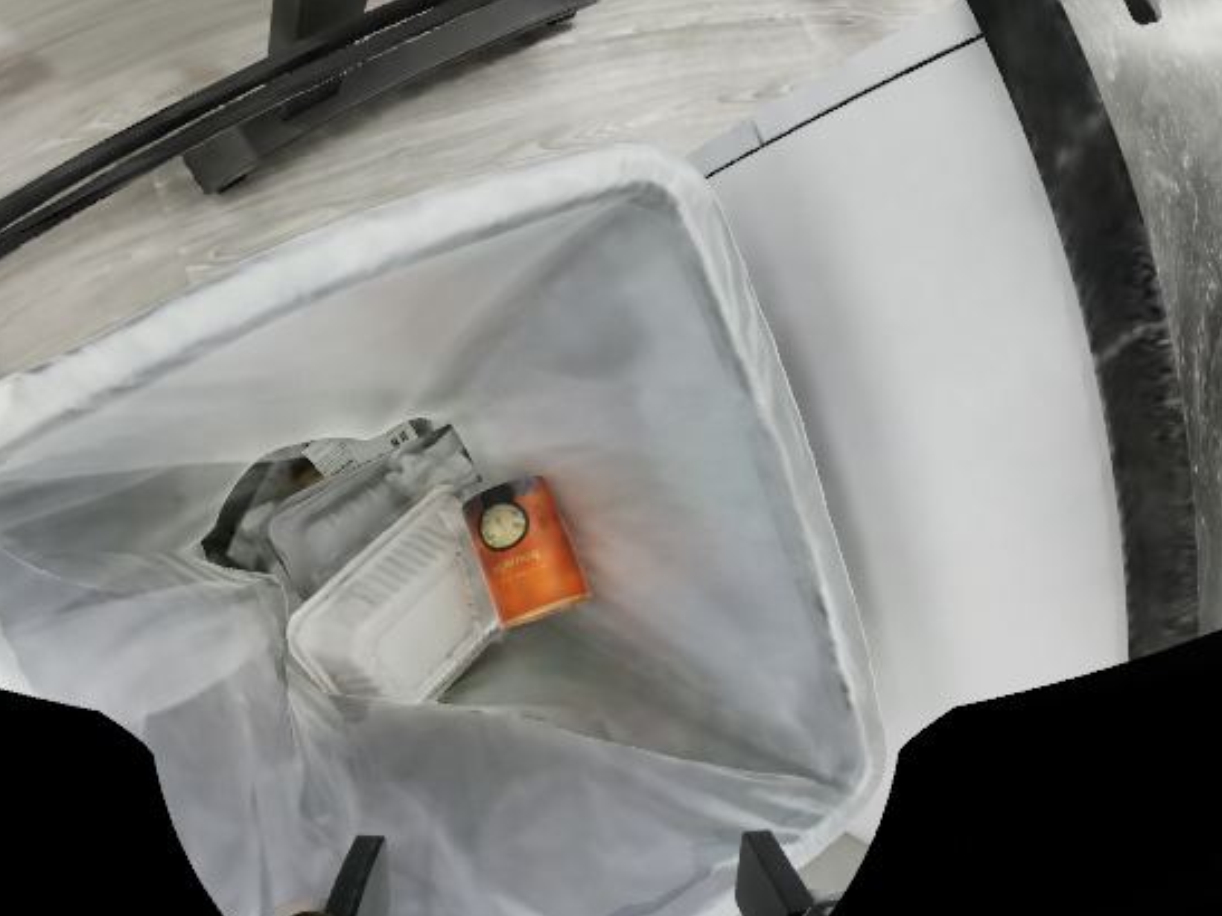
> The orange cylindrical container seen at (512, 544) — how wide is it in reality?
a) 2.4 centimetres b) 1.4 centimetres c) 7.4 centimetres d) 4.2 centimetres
c)
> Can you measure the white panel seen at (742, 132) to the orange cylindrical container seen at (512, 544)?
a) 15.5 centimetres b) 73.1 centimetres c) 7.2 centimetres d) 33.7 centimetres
d)
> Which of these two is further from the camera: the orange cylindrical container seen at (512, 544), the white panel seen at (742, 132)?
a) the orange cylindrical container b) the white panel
a)
